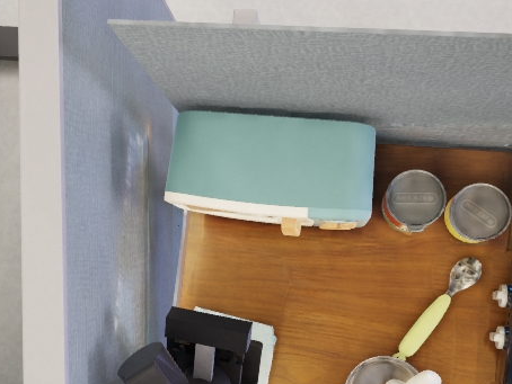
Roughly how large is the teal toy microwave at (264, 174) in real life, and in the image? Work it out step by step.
Actual span ≈ 22.8 cm
Edge pixels: (169, 167), (373, 182)
Span in the image = √((373 - 169)² + (182 - 167)²) = 205 px
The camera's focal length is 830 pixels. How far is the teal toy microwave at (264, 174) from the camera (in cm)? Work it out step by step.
Distance = focal length × actual span / span in the image = 830 × 22.8 / 205 = 92.3 cm
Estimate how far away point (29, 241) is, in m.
0.78
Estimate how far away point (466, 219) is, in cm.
97.0
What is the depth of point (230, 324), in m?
0.88
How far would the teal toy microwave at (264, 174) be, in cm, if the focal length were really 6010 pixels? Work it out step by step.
Distance = focal length × actual span / span in the image = 6010 × 22.8 / 205 = 668.4 cm
